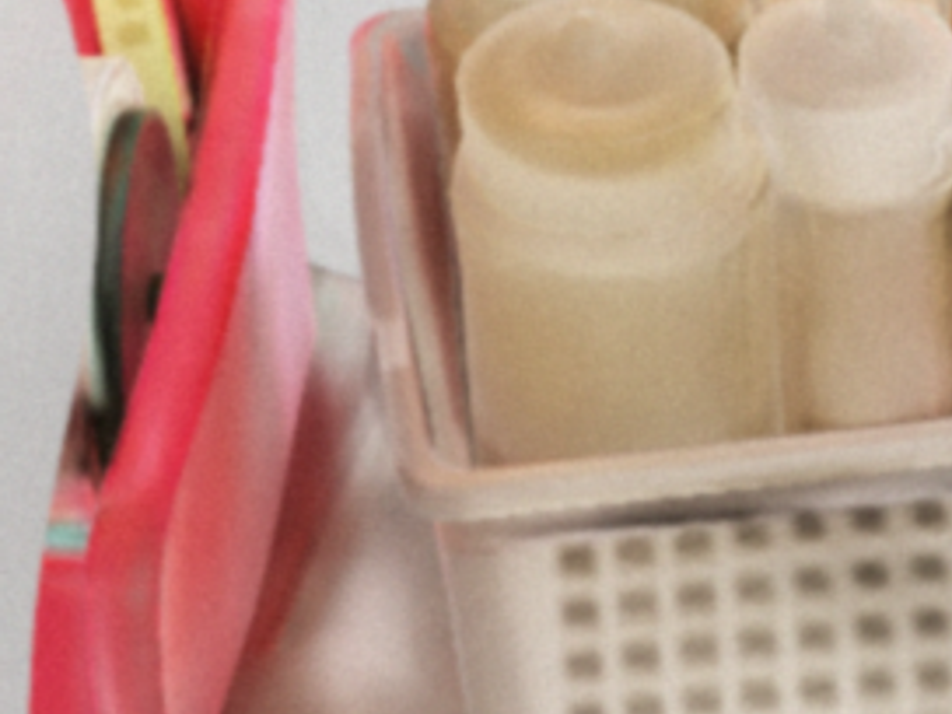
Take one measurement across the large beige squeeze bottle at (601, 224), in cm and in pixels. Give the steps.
Physical size ≈ 6.3 cm
Edge pixels: (455, 238), (773, 209)
Size in the image = sqrt((773 - 455)^2 + (238 - 209)^2) = 319 px
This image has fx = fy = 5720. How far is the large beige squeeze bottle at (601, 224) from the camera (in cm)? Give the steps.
Depth = focal length * physical size / size in the image = 5720 * 6.3 / 319 = 113.0 cm
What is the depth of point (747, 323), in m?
1.144
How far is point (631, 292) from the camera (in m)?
1.122
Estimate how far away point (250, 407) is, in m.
1.249
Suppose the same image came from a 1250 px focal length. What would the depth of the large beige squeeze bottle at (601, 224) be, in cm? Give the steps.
Depth = focal length * physical size / size in the image = 1250 * 6.3 / 319 = 24.7 cm
